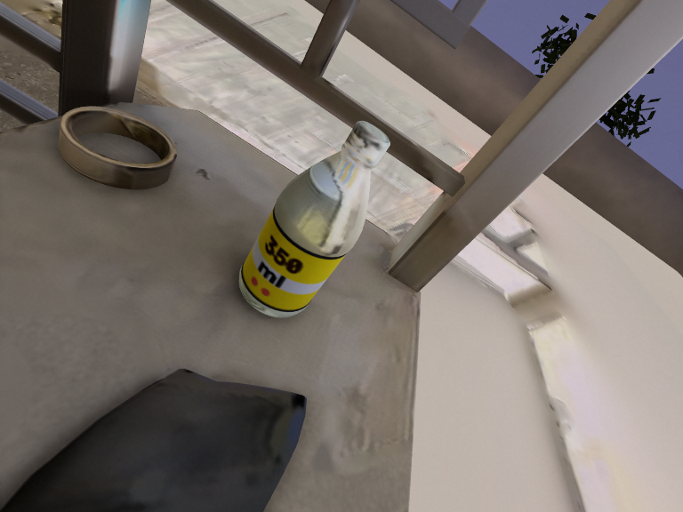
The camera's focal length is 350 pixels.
How far should the jaws open to grab the bottle seen at x=335, y=187?

About 2.6 inches.

I want the one farther from the camera, the bottle seen at x=335, y=187 or the tape roll.

The tape roll.

